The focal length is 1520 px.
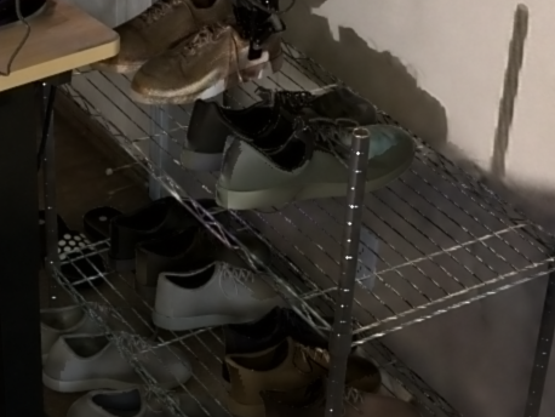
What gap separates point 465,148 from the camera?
2410 millimetres

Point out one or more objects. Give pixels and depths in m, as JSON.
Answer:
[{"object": "brown shoe", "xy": [176, 72], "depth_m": 2.465}]

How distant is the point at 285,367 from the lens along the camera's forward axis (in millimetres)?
2493

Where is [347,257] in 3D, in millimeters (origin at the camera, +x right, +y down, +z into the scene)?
(88, 62, 1932)

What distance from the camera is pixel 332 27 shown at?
261.9 centimetres

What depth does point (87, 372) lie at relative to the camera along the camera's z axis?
2742mm

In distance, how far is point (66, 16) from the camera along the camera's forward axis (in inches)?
85.84

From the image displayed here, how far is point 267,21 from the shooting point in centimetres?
246.2

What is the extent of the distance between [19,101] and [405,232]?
721mm

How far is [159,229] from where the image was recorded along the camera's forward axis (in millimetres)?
2814

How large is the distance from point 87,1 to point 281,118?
1177mm

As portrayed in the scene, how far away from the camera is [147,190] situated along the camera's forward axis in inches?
132.08

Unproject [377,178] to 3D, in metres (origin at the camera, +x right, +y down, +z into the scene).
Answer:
(0.148, -0.044, 2.289)
